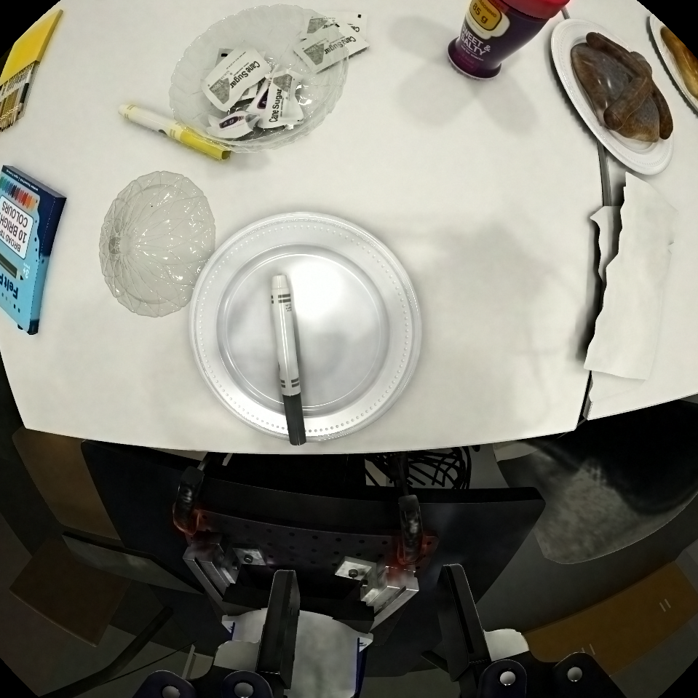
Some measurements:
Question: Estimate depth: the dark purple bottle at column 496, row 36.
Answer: I'd say 4.7 inches.

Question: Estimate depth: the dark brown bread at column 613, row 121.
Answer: I'd say 6.4 inches.

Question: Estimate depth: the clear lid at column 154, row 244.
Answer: I'd say 8.0 inches.

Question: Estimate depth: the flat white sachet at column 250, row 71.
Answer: I'd say 6.7 inches.

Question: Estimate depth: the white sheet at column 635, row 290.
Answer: I'd say 8.9 inches.

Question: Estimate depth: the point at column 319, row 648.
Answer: I'd say 8.6 inches.

